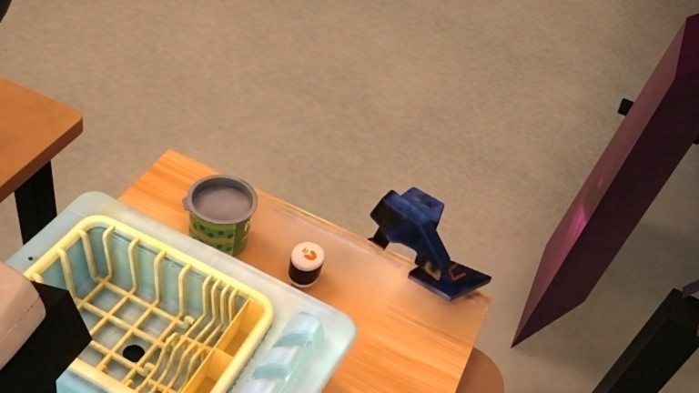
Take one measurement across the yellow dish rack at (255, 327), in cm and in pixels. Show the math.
Real size ~ 18.5 cm
Edges: (33, 263), (239, 371)
Size in the image = sqrt((239 - 33)**2 + (371 - 263)**2) = 233 px
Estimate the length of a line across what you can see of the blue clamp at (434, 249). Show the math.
Real size ~ 13.8 cm
Edges: (380, 199), (476, 288)
Size in the image = sqrt((476 - 380)**2 + (288 - 199)**2) = 131 px
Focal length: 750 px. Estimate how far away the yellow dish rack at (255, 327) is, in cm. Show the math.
Depth = focal length * real size / size in the image = 750 * 18.5 / 233 = 59.5 cm
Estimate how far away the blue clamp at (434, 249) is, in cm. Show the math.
Depth = focal length * real size / size in the image = 750 * 13.8 / 131 = 79.0 cm
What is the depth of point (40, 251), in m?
0.60
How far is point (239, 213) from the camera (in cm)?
72.5
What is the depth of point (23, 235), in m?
1.01
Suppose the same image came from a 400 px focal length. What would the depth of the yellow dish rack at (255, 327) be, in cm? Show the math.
Depth = focal length * real size / size in the image = 400 * 18.5 / 233 = 31.8 cm
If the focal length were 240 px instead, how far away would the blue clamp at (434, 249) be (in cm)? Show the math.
Depth = focal length * real size / size in the image = 240 * 13.8 / 131 = 25.3 cm
